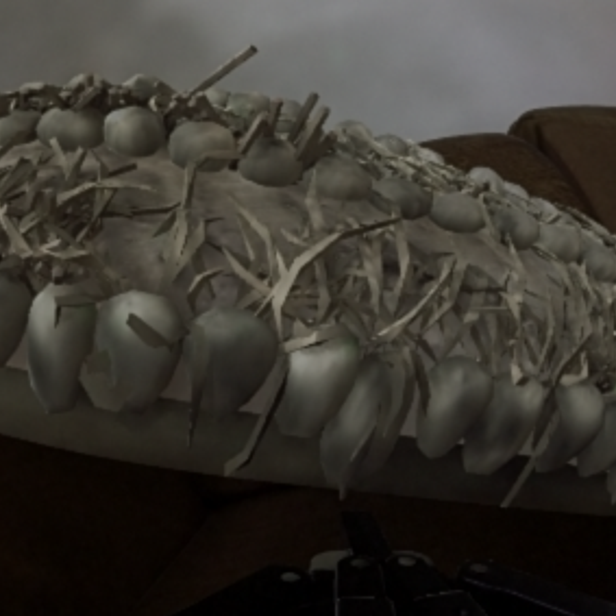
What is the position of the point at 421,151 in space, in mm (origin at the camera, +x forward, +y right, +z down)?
(155, 37, -52)

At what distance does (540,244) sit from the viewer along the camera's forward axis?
126mm

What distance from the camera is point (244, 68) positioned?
0.988 m

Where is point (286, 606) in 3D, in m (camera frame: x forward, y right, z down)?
(0.096, -0.004, 0.066)

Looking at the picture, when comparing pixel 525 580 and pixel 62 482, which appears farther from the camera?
pixel 62 482

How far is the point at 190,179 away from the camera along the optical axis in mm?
98

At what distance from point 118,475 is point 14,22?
4.165ft

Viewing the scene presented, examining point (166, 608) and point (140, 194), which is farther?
point (166, 608)

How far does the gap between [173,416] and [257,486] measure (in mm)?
455

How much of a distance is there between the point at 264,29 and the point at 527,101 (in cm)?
57.3

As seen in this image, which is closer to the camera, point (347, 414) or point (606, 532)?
point (347, 414)

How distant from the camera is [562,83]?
95.6 centimetres

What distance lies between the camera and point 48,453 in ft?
0.998

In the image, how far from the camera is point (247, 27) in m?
0.988

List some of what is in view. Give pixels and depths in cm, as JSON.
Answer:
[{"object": "throw pillow", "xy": [118, 247], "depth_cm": 9.2}]

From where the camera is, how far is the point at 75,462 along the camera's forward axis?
328 mm

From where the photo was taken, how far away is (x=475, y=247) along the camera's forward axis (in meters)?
0.124

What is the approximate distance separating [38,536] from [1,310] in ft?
0.779
